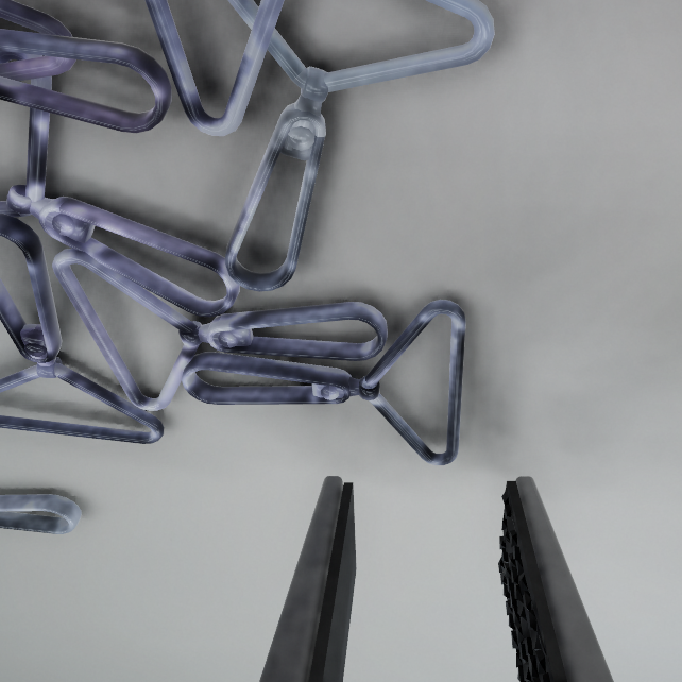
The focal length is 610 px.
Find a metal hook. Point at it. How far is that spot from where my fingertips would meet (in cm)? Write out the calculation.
Where the fingertips would meet: at (428, 524), depth ≈ 14.0 cm
Metal hook: at (367, 388), depth ≈ 13.7 cm
Forward = object depth − fingertip depth = 13.7 − 14.0 = -0.3 cm
Right of the fingertips ≈ -1.4 cm
Down from the fingertips ≈ -3.2 cm
Total distance = √(forward² + right² + down²) = √((-0.3)² + (-1.4)² + (-3.2)²) = 3.5 cm
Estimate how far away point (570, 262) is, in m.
0.120
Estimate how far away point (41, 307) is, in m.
0.124
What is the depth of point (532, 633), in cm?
10.1
